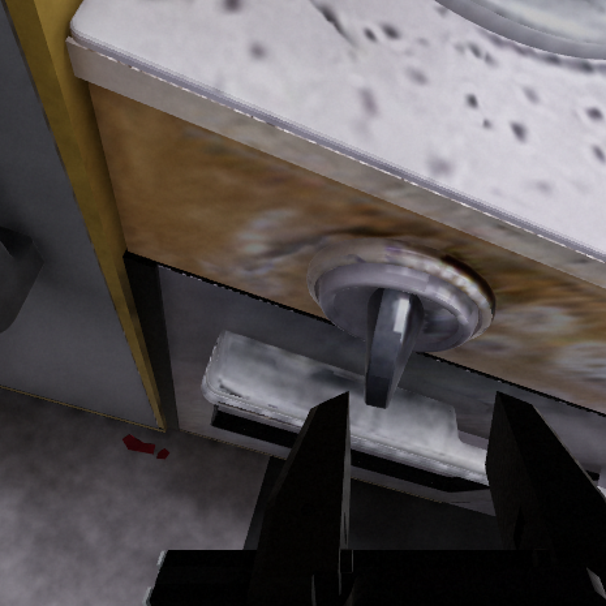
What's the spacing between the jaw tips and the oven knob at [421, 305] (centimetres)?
3.3 centimetres

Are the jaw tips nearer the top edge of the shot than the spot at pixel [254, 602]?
yep

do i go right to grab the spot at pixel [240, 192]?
nope

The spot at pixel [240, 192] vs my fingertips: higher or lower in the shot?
higher

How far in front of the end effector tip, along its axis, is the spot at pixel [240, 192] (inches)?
1.0 inches

